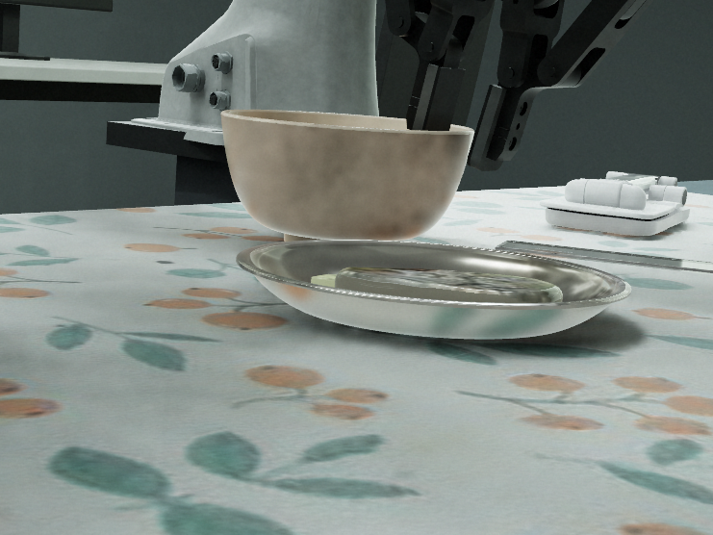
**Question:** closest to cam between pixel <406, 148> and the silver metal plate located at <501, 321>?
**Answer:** The silver metal plate located at <501, 321>, it seems.

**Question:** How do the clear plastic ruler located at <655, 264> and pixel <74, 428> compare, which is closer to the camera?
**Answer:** It looks like pixel <74, 428> is nearer.

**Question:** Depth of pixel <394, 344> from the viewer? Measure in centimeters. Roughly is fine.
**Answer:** Roughly 46 cm from the viewpoint.

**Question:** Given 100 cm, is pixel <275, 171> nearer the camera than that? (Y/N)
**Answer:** Y

